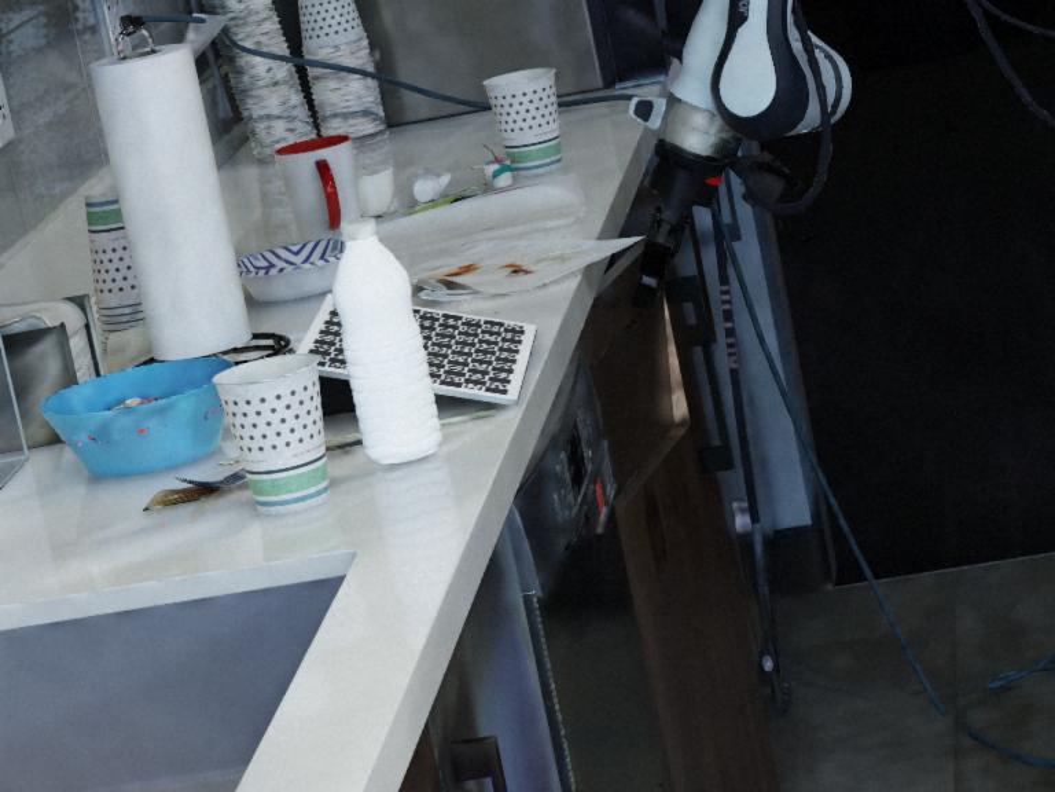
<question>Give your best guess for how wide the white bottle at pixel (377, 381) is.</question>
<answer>Approximately 0.2 ft</answer>
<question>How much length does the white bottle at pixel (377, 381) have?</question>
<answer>Approximately 0.6 ft</answer>
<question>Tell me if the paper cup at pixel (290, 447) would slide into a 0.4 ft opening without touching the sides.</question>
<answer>Yep</answer>
